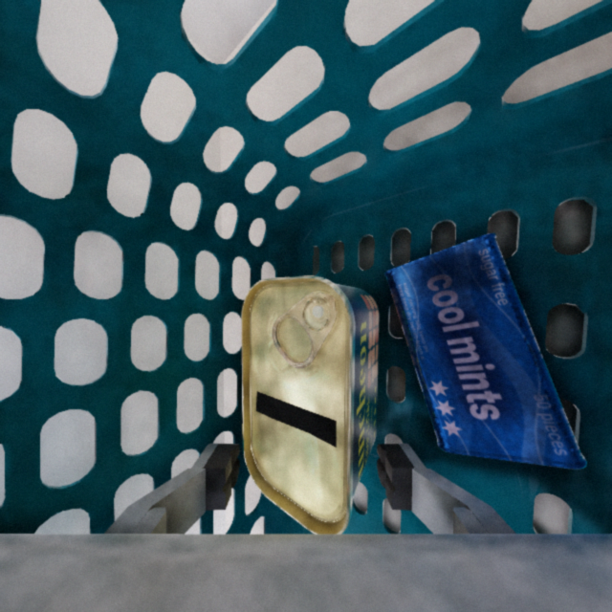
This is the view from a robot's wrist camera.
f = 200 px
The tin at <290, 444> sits 8.4 centimetres from the camera.
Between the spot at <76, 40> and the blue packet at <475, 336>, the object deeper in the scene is the spot at <76, 40>.
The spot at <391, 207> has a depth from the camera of 10.2 centimetres.
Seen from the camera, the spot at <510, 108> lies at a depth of 6.1 centimetres.
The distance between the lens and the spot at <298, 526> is 14.3 centimetres.
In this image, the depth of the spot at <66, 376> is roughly 11.7 centimetres.
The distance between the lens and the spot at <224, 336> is 19.9 centimetres.
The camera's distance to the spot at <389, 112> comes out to 6.4 centimetres.
